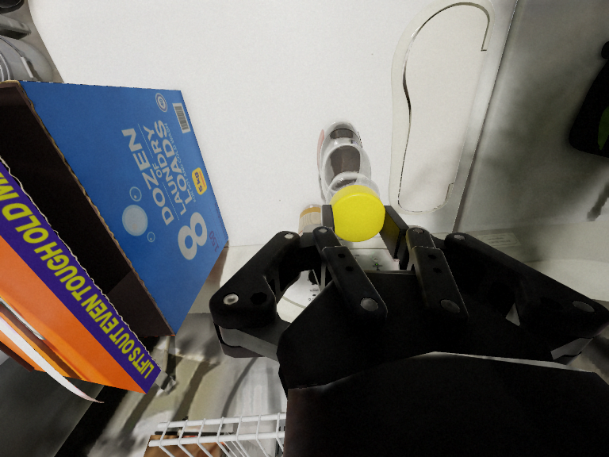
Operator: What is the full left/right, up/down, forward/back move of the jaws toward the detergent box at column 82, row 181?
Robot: Left 229 millimeters, then up 15 millimeters, then forward 30 millimeters
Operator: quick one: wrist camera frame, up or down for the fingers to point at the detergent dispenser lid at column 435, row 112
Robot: Up
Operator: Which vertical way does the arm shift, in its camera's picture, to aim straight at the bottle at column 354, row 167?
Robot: Up
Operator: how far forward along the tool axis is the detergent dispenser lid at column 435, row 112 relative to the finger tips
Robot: 263 millimeters
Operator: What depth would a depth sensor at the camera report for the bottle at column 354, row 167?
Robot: 206 millimeters
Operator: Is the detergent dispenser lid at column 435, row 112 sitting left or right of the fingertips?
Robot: Right
